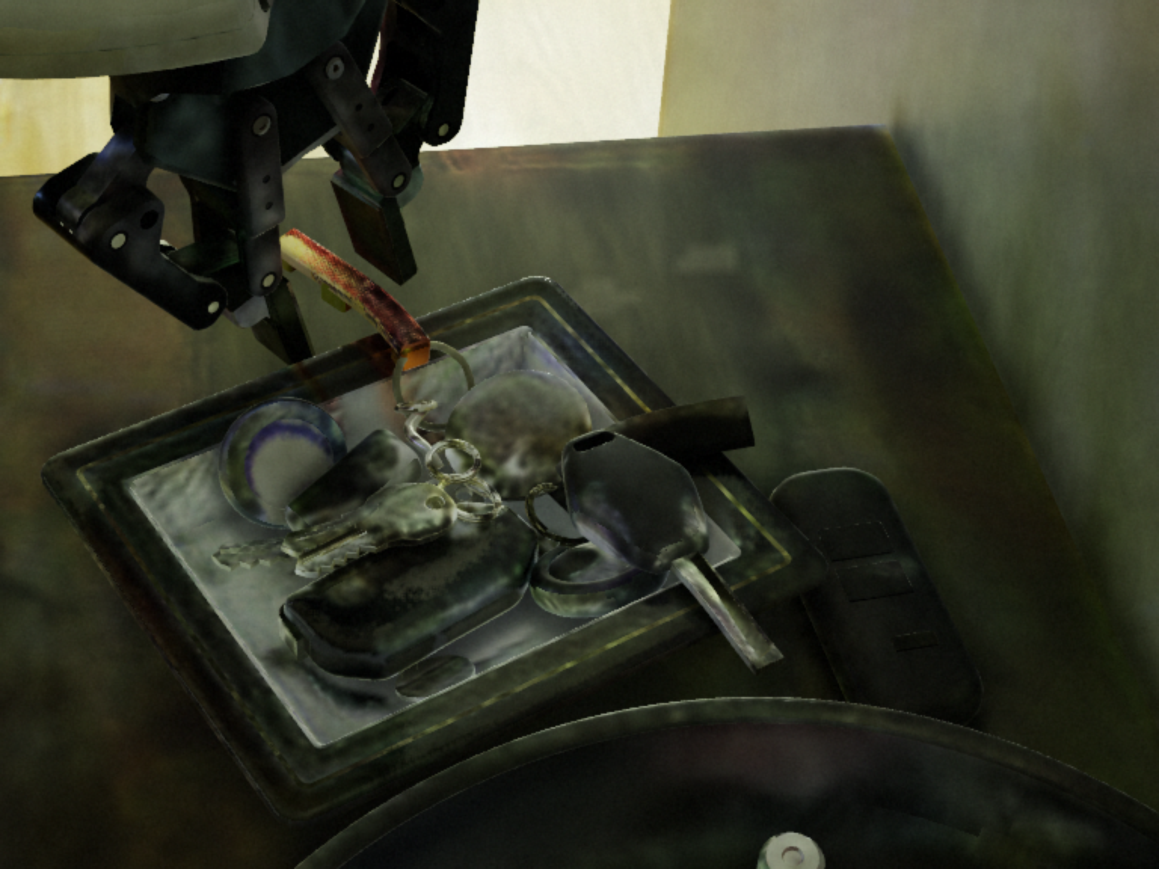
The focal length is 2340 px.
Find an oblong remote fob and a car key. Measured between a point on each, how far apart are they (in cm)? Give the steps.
Oblong remote fob: pixel (367, 616), depth ~ 60.0 cm
Car key: pixel (630, 497), depth ~ 61.4 cm
Difference across the image ~ 7.4 cm
Depth difference = 61.4 - 60.0 = 1.4 cm
Straight-line distance = sqrt(difference across the image**2 + depth difference**2) = sqrt(7.4**2 + 1.4**2) = 7.5 cm
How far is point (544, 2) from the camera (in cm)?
222.1
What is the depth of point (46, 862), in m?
0.564
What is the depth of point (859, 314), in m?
0.732
